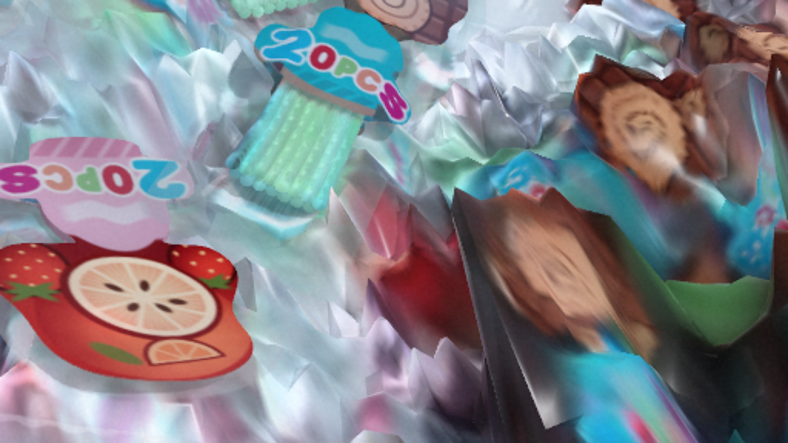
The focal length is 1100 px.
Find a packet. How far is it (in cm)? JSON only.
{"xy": [302, 82], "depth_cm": 32.2}
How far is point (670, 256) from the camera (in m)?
0.351
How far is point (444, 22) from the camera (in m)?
0.364
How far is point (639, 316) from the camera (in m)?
0.283
